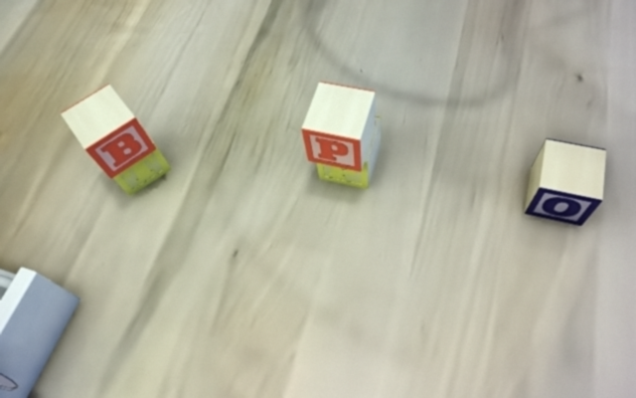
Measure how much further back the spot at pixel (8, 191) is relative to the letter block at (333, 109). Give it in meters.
0.068 meters, approximately.

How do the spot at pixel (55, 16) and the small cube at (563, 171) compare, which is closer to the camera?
It looks like the small cube at (563, 171) is nearer.

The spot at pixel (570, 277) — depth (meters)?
The depth is 0.262 meters.

